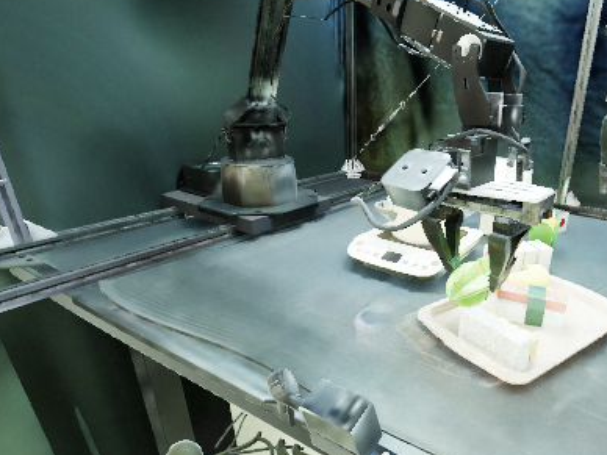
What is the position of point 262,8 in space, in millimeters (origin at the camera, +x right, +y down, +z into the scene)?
(-37, -303, 614)

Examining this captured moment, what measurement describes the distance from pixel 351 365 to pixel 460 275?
5.63 inches

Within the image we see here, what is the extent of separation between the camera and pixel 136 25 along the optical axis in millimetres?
855

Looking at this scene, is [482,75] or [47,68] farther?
[47,68]

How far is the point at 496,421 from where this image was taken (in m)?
0.266

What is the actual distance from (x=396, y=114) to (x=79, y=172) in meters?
0.683

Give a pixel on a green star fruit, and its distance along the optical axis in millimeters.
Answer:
(460, 283), 375 millimeters

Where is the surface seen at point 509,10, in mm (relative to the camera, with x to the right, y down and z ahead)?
(445, -461, 763)

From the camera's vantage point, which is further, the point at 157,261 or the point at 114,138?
the point at 114,138

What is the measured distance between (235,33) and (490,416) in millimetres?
897

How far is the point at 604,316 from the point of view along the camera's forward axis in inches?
14.37

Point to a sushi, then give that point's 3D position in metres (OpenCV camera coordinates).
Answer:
(535, 299), at (0.253, 0.079, 0.362)

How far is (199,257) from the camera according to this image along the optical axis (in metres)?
0.647

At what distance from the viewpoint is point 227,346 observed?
0.413 m

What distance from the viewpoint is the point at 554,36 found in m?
0.707

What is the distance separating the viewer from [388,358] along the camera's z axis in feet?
1.179

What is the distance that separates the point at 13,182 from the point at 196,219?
0.794 ft

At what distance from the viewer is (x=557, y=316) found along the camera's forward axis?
0.351 m

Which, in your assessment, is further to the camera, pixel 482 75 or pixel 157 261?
pixel 157 261
